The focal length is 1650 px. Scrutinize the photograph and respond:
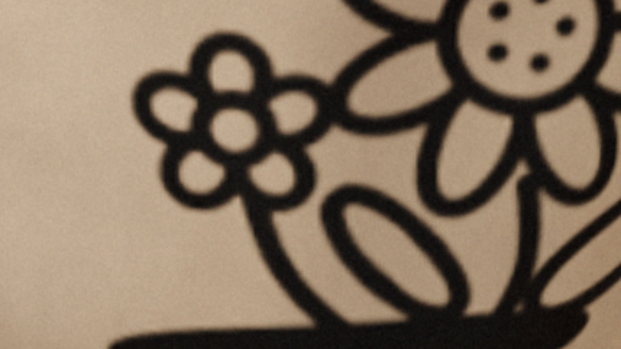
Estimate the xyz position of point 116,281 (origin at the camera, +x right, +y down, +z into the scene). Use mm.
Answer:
(-18, 10, 158)

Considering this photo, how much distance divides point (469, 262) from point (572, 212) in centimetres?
1.1

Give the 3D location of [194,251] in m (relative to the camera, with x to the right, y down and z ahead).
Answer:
(-0.011, 0.007, 0.155)

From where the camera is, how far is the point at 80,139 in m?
0.154

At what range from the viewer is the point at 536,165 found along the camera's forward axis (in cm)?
15.5

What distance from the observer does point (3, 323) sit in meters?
0.166

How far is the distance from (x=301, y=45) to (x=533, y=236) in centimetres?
3.1

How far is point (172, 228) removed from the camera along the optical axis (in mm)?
154

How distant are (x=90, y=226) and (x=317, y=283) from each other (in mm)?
22

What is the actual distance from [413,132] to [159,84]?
2.3 centimetres

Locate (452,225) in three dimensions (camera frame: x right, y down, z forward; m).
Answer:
(0.013, 0.005, 0.155)

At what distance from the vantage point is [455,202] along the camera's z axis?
0.507 feet

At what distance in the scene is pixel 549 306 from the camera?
0.162 metres

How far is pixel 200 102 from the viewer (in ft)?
0.487

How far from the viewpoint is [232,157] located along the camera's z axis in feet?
0.492

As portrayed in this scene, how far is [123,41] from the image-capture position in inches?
5.84
